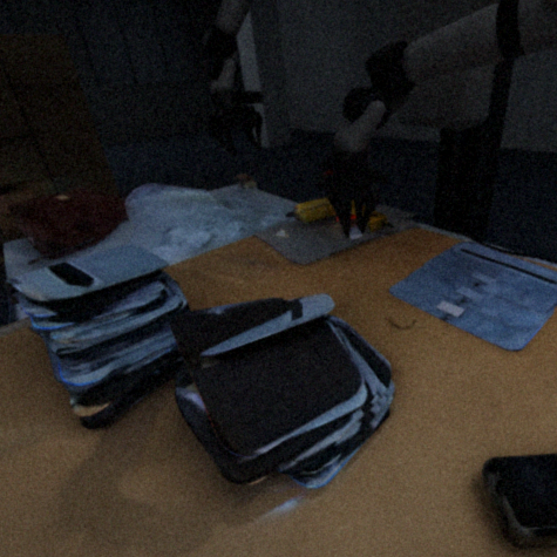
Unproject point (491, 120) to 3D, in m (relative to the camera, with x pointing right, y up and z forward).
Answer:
(0.455, 0.337, 0.658)

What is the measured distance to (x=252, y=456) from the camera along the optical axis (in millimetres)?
288

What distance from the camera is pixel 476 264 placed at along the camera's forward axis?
1.741 feet

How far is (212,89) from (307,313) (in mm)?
695

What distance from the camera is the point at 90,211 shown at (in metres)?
1.077

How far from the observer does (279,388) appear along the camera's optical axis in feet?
1.034

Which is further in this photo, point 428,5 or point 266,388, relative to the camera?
point 428,5

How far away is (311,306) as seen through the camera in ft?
1.256

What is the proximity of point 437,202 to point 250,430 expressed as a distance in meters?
0.721

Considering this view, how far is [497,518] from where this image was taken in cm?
23.6

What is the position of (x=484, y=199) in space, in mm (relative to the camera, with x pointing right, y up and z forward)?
(498, 189, 759)

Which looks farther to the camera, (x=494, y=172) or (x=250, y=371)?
(x=494, y=172)

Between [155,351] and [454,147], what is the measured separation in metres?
0.704

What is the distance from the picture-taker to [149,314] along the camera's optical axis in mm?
424

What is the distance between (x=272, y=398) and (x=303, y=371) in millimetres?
37

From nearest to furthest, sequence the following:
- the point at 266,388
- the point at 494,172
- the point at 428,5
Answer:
the point at 266,388 < the point at 428,5 < the point at 494,172

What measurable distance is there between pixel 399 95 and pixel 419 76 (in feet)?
0.123

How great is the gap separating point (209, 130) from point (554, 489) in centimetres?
85.7

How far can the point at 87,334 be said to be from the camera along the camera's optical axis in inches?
15.10

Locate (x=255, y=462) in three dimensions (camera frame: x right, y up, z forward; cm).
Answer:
(-1.5, -14.1, 28.5)

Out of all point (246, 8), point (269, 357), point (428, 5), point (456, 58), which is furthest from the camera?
point (246, 8)

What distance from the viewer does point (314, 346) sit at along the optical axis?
1.132 ft

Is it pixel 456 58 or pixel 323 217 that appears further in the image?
pixel 323 217
